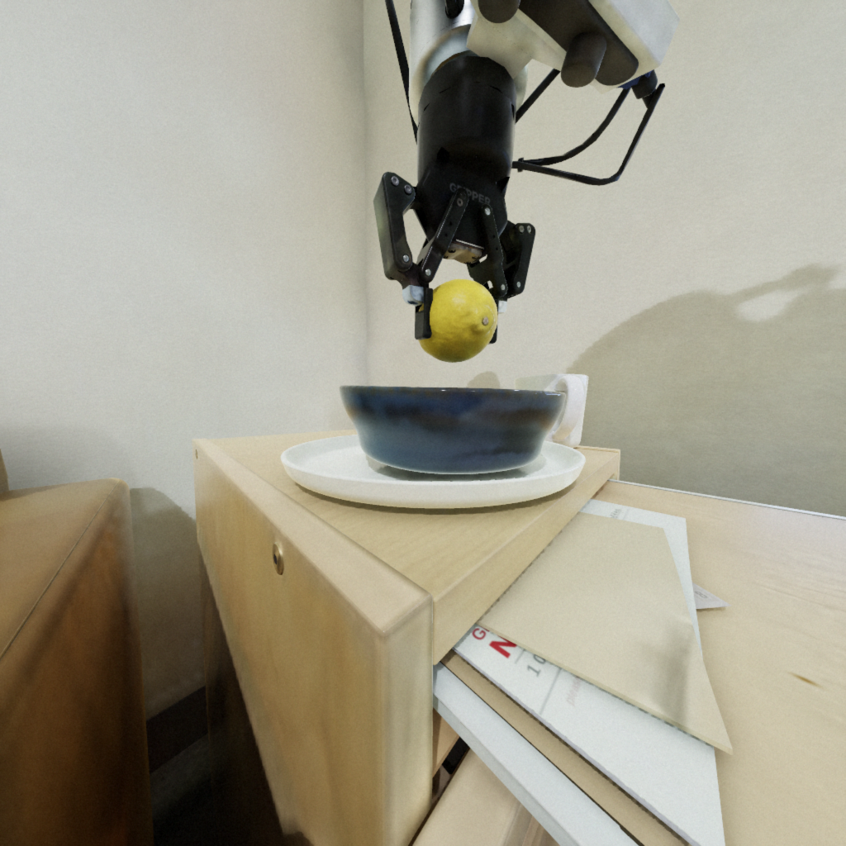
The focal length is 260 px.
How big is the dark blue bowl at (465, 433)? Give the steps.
Real span ≈ 13.2 cm
Edges: (355, 428), (548, 432)
Span in the image = sqrt((548 - 355)^2 + (432 - 428)^2) = 193 px
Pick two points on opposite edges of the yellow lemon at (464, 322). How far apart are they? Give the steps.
Real span ≈ 5.5 cm
Edges: (429, 312), (494, 332)
Span in the image = sqrt((494 - 429)^2 + (332 - 312)^2) = 68 px
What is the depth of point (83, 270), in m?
0.471
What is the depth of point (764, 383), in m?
0.322
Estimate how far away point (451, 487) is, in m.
0.128
